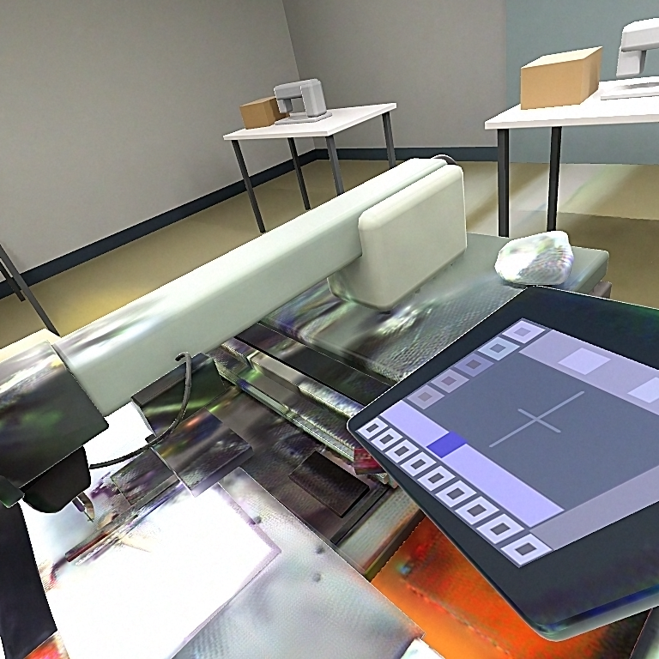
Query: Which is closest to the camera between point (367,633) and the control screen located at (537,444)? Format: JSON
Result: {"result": "control screen located at (537,444)"}
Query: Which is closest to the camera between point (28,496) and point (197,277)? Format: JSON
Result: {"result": "point (28,496)"}
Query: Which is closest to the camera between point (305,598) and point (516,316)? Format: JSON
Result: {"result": "point (516,316)"}
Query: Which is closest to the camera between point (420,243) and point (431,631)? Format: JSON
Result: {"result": "point (431,631)"}
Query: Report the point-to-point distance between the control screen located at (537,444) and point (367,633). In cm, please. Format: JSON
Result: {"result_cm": 26.4}
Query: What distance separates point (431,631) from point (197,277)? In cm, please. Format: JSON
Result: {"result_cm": 49.8}
